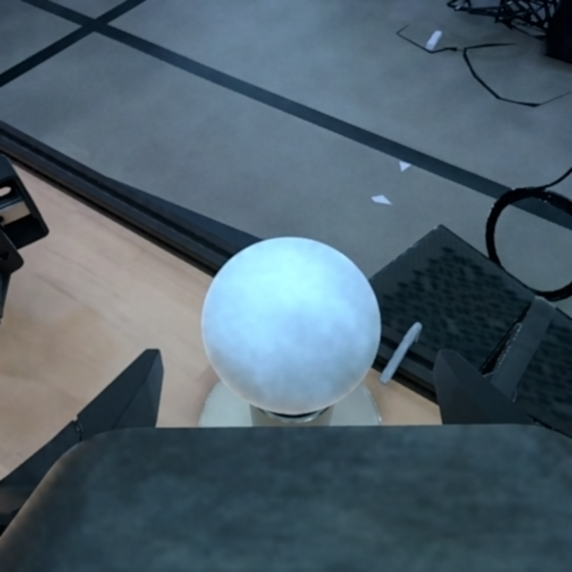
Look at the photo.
Where along the depth axis is the spot at pixel (435, 124), counting from the camera? -> 1.744 m
Where along the depth axis is the spot at pixel (17, 346), counting from the camera? -> 0.310 m
Where along the depth axis is the spot at pixel (63, 113), counting from the camera? -> 1.762 m
Where along the depth axis is the spot at pixel (186, 124), counting from the camera? -> 1.734 m
Where along the depth axis is the spot at pixel (56, 497), counting from the camera? -> 0.031 m
Where along the depth axis is the spot at pixel (1, 403), counting from the camera? -> 0.289 m
